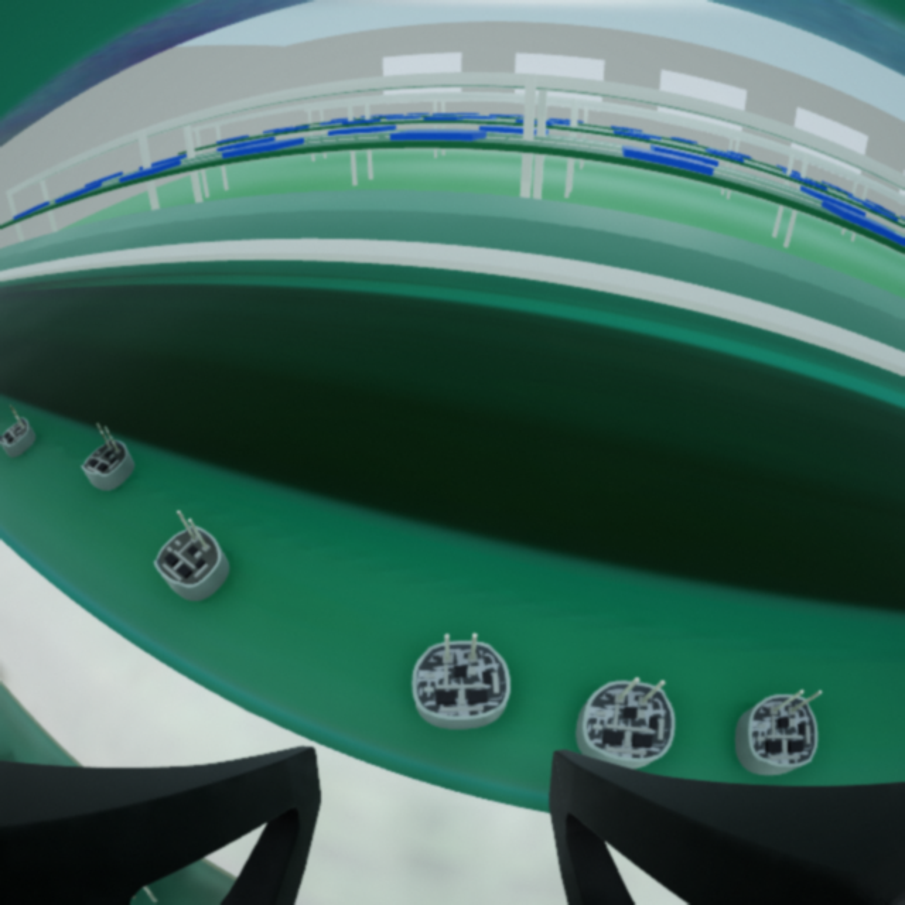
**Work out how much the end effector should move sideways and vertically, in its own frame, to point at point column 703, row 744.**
3.3 inches right, then 1.0 inches down

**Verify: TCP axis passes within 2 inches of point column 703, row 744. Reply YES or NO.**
NO

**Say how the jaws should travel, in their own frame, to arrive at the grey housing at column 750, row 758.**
3.7 inches right, then 1.0 inches down, then 1.1 inches forward

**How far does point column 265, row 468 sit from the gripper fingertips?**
6.5 inches

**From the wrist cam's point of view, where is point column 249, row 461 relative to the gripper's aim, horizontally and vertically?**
3.7 inches left, then 2.9 inches up

